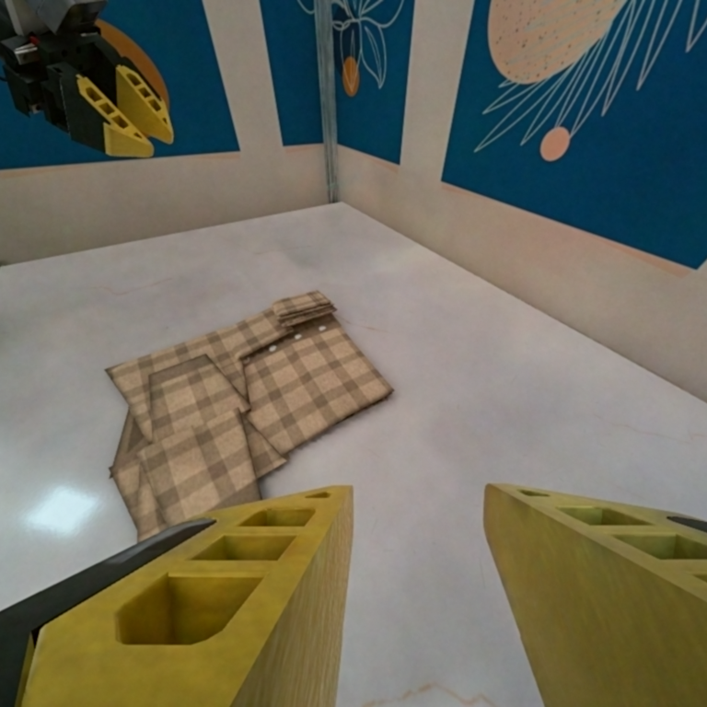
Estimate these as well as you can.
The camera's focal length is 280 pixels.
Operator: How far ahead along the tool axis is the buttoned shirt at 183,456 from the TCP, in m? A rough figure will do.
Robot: 0.18
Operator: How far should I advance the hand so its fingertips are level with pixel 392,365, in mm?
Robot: 300
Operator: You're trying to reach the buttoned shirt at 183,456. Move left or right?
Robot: left
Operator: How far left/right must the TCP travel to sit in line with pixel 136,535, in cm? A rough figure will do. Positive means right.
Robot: -21
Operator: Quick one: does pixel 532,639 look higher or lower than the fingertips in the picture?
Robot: lower
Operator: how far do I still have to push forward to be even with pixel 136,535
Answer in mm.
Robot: 139
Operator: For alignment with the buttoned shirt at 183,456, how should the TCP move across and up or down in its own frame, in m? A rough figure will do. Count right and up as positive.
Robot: (-0.19, -0.08)
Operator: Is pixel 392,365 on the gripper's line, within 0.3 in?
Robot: no
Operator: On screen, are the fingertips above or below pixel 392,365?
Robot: below
